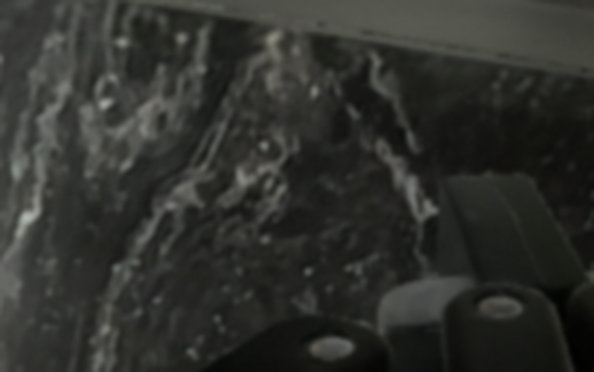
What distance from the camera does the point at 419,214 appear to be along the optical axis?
0.777ft

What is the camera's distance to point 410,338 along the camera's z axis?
0.424 feet

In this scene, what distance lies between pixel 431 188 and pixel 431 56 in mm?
26

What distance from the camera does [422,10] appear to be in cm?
28.6

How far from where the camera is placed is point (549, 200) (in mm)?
240

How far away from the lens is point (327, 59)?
0.744 ft

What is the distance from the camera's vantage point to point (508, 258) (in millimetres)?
140

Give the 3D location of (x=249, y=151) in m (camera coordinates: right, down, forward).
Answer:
(-0.009, -0.007, 0.229)

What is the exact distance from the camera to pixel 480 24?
0.28 meters

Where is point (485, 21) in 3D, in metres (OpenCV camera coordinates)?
(0.045, -0.039, 0.288)

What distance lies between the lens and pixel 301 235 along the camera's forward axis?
0.770 feet

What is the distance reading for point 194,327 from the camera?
23.6 centimetres

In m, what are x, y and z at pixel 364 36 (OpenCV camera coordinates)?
(0.013, -0.029, 0.235)
